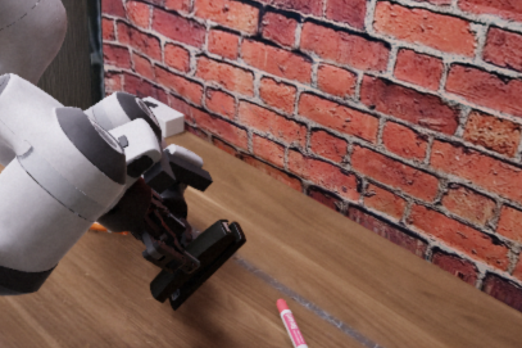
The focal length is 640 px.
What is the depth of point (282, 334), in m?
1.00
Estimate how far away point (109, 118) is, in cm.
100.2
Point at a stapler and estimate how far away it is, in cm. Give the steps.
Position in the image: (226, 236)
Edges: (157, 300), (238, 222)
Size in pixels = √((238 − 157)² + (300 − 222)²) = 112 px
Physical size ≈ 15.5 cm
Distance from the camera = focal length × physical size / size in pixels = 640 × 15.5 / 112 = 88.6 cm
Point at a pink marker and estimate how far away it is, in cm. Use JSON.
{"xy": [294, 334], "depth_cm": 97.7}
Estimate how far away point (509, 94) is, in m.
0.97
